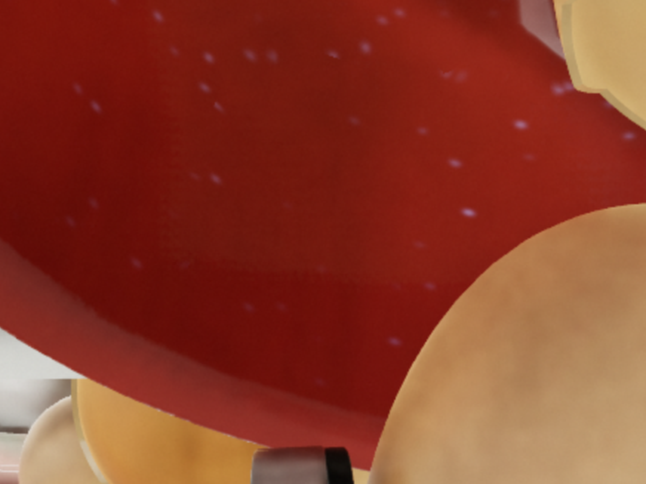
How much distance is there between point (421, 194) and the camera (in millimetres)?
191

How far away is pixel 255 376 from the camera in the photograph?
6.89 inches

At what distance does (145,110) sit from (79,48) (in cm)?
1.1

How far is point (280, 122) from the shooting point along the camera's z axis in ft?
0.600

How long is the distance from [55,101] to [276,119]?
1.26 inches

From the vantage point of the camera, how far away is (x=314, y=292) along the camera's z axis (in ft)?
0.597

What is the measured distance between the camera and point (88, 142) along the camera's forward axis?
0.162 metres

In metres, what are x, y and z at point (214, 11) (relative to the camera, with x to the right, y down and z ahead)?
(-0.012, -0.025, 0.176)

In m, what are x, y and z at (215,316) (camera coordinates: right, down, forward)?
(-0.011, 0.008, 0.173)

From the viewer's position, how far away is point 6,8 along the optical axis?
0.493 feet

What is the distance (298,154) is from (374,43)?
0.052ft

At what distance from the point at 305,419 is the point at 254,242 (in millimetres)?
20

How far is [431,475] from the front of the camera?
104 millimetres

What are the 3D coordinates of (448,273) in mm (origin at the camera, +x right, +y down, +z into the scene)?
(14, 4, 190)

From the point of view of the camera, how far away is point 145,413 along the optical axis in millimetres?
271

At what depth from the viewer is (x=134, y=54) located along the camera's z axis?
0.168m
